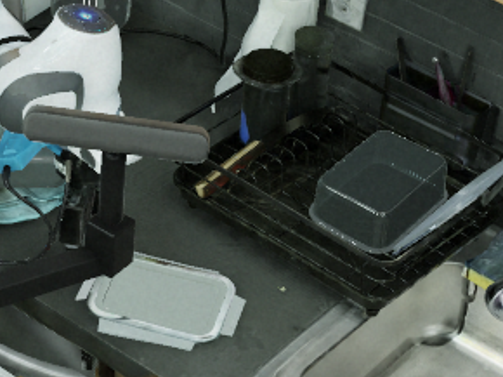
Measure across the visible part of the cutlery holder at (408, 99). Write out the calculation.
True size ~ 9.4 cm
Opposite edges: (418, 140), (448, 80)
Size in the image = sqrt((448 - 418)**2 + (140 - 80)**2) = 67 px
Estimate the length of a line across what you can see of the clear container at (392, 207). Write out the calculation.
True size ~ 13.3 cm
Opposite edges: (347, 154), (412, 229)
Size in the image = sqrt((412 - 347)**2 + (229 - 154)**2) = 99 px
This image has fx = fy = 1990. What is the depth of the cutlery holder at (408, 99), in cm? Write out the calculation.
Depth = focal length * true size / size in the image = 1990 * 9.4 / 67 = 279.2 cm
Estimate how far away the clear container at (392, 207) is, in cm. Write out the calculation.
Depth = focal length * true size / size in the image = 1990 * 13.3 / 99 = 267.3 cm
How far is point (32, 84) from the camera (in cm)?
232.9
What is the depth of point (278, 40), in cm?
285.1
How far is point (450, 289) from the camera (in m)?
2.730
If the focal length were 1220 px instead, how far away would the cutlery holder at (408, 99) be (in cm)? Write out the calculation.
Depth = focal length * true size / size in the image = 1220 * 9.4 / 67 = 171.2 cm
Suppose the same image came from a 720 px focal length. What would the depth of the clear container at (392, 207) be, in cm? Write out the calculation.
Depth = focal length * true size / size in the image = 720 * 13.3 / 99 = 96.7 cm
